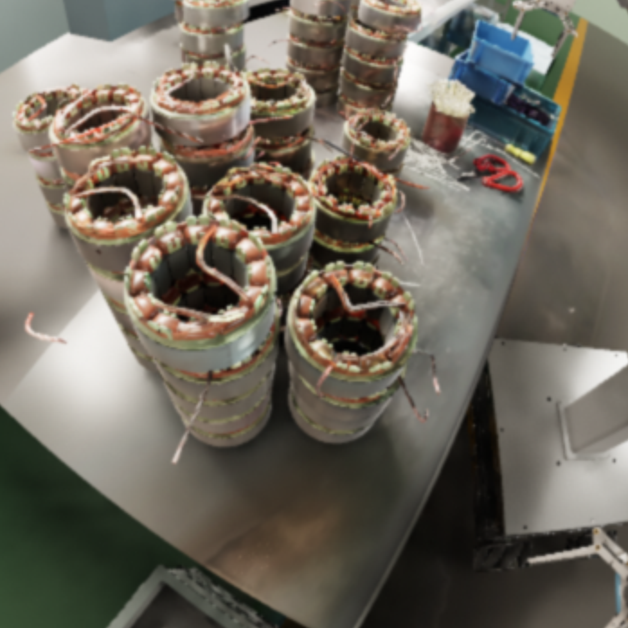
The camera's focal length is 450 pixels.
Operator: Please tell me the depth of the red cup at (443, 125) as seen from the camera. Use a full sentence.
Robot: The scene depth at the red cup at (443, 125) is 85.7 cm.
Operator: Which has the larger distance to the camera, the stator at (348, 288) or the point at (459, 94)? Use a full sentence.
Robot: Seen from the camera, of the stator at (348, 288) and the point at (459, 94) the further one is the point at (459, 94).
Operator: What's the distance from my viewpoint to the point at (189, 528)? Use a full sentence.
Robot: Measured from the camera, the point at (189, 528) is 48.2 cm away.
Operator: In this picture, how far from the camera is the point at (326, 227)? Use a full sentence.
Robot: From where the picture was taken, the point at (326, 227) is about 56.9 cm away.
Operator: Work out how far the blue bin at (484, 51) is from the camera's viewpoint. Use a full sentence.
Robot: In this image, the depth of the blue bin at (484, 51) is roughly 81.7 cm.
Operator: Find the depth of the point at (143, 432). Use a full sentence.
Robot: From the lens, the point at (143, 432) is about 53.8 cm away.
Operator: Camera distance of the point at (173, 42)? Use a full sentence.
Robot: The distance from the camera to the point at (173, 42) comes out to 110.7 cm.
Operator: Depth to the point at (24, 290), please. Use a full sentence.
Robot: The depth of the point at (24, 290) is 62.9 cm.
